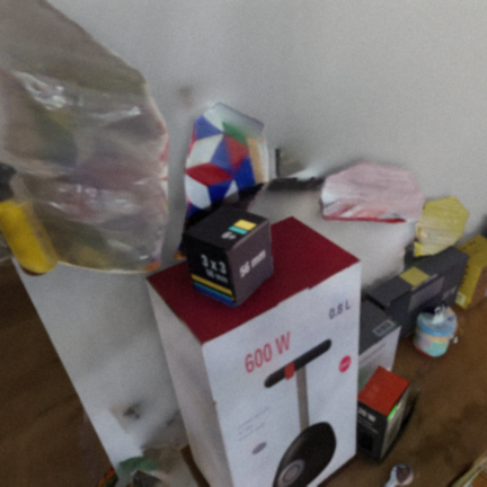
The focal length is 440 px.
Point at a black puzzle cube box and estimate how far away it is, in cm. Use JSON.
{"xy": [222, 247], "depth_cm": 37.5}
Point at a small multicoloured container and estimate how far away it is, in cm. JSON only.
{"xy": [434, 330], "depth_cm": 75.1}
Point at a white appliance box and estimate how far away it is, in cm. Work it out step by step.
Position in the image: (282, 423)
Edge pixels: (173, 386), (358, 336)
Size in the image = sqrt((358 - 173)**2 + (386 - 336)**2) = 192 px
True size ~ 22.2 cm
Distance from the camera = focal length * true size / size in the image = 440 * 22.2 / 192 = 50.9 cm
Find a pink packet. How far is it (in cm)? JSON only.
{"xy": [342, 201], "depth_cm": 58.2}
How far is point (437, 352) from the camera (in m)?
0.779
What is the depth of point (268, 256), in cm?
42.9
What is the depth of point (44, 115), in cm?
32.2
